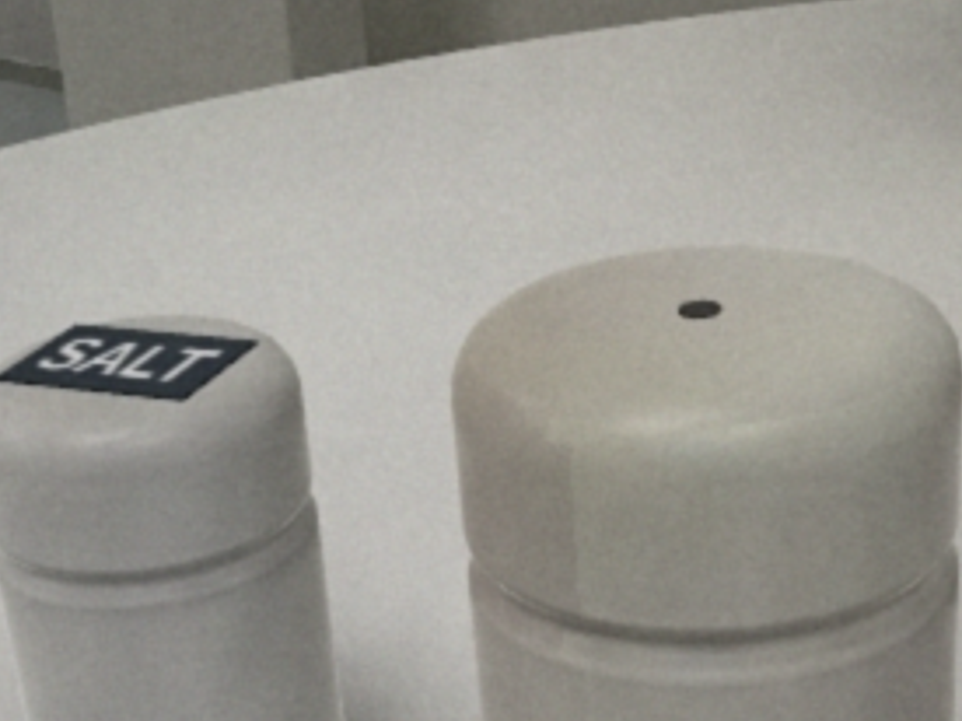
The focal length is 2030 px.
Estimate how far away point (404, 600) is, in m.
0.293
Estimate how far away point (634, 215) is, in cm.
43.6
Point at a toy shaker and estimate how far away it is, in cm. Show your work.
Location: (774, 628)
Endpoints: (480, 696), (955, 696)
Span in the image = 955 − 480 = 475 px
Physical span ≈ 3.5 cm
Depth = focal length × physical span ÷ span in the image = 2030 × 3.5 ÷ 475 = 15.0 cm
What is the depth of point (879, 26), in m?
0.560
